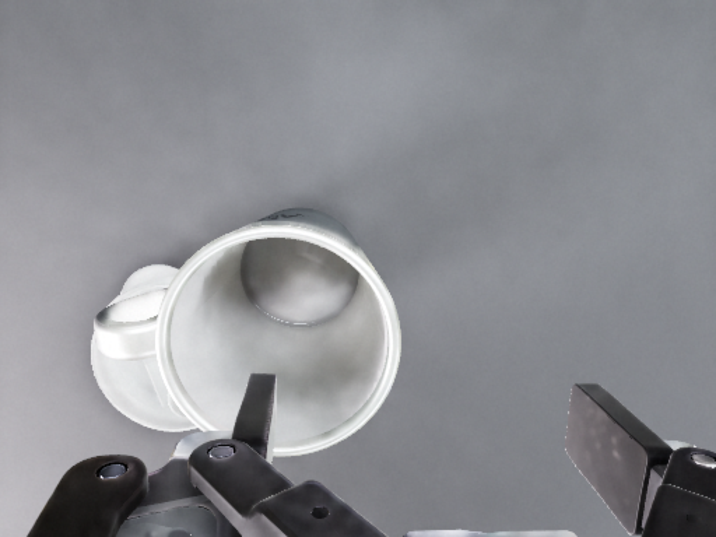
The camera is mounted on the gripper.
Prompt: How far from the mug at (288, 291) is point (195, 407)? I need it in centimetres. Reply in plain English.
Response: Roughly 11.9cm.

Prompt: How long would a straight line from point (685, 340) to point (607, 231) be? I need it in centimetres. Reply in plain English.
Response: About 8.6cm apart.

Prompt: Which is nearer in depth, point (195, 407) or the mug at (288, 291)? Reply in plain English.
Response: That's point (195, 407).

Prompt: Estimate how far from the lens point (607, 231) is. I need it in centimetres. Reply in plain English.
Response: Approximately 31.8cm.

